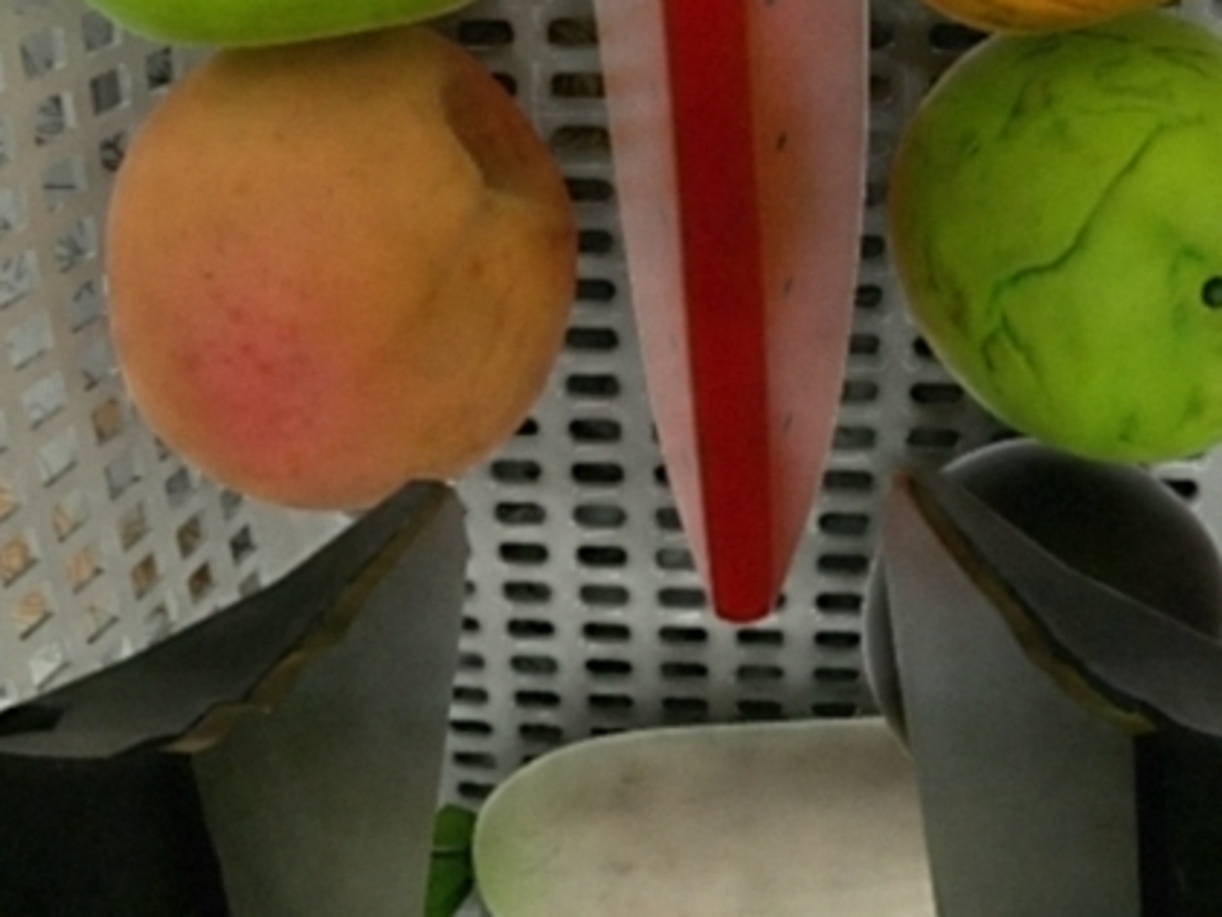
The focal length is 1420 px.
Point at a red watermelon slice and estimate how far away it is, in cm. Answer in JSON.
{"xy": [732, 291], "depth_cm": 18.8}
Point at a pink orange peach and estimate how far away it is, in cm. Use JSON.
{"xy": [312, 309], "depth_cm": 17.7}
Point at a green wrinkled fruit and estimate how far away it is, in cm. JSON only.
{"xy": [1191, 216], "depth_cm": 17.1}
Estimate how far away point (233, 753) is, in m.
0.076
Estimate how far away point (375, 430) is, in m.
0.188
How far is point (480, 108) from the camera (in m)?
0.209
